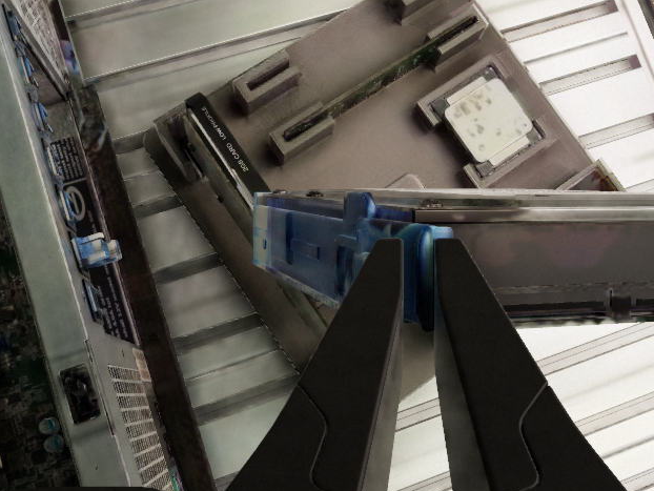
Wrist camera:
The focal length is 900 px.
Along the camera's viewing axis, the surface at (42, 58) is 46 centimetres out.
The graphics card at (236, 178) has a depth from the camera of 45 centimetres.
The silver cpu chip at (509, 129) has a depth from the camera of 52 centimetres.
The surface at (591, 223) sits 16 centimetres from the camera.
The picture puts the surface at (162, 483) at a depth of 42 centimetres.
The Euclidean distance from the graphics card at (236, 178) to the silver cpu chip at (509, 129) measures 17 centimetres.
